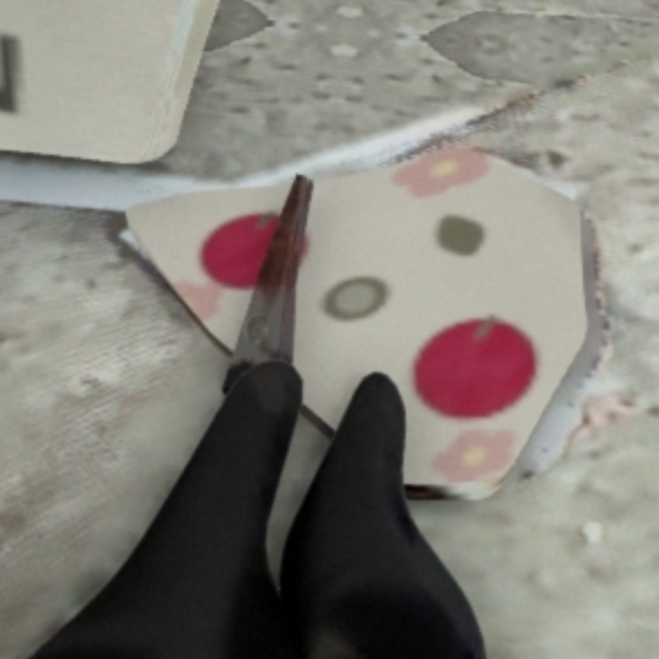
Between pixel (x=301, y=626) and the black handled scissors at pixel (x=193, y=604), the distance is 1.5 cm.
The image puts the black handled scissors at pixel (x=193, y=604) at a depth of 11.8 cm.
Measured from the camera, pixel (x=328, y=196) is 17.7 cm away.
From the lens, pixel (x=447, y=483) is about 13.7 cm away.
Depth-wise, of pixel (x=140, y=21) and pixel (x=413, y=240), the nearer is pixel (x=140, y=21).
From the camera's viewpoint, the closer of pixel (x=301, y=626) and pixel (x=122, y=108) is pixel (x=301, y=626).
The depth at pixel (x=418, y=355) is 15.3 cm.
